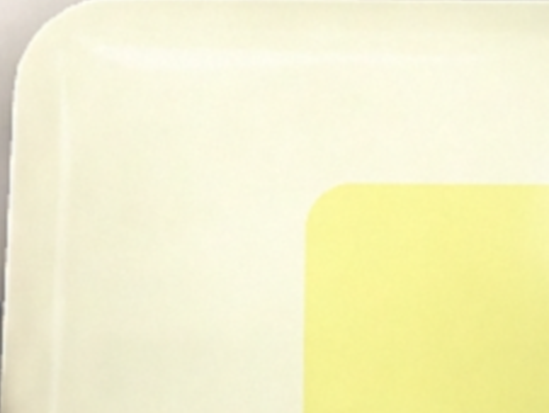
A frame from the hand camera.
Prompt: How far off is point (239, 232) from whoever took this picture?
Response: 0.086 m

Prompt: please estimate depth for point (166, 161)
Response: 0.087 m

Prompt: Depth of point (122, 86) from the viewer?
Response: 0.087 m

Prompt: Distance of point (263, 363) from the lens?
Response: 0.085 m

Prompt: Depth estimate for point (185, 105), please.
Response: 0.087 m

